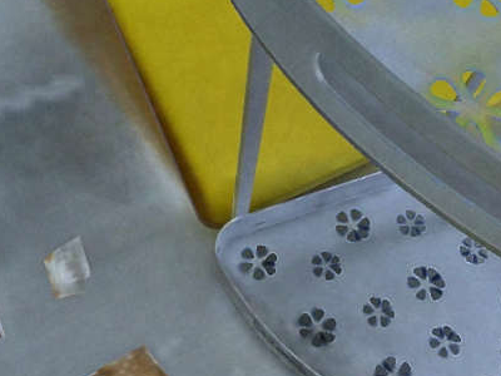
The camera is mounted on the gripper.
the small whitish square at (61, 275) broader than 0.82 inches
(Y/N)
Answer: Y
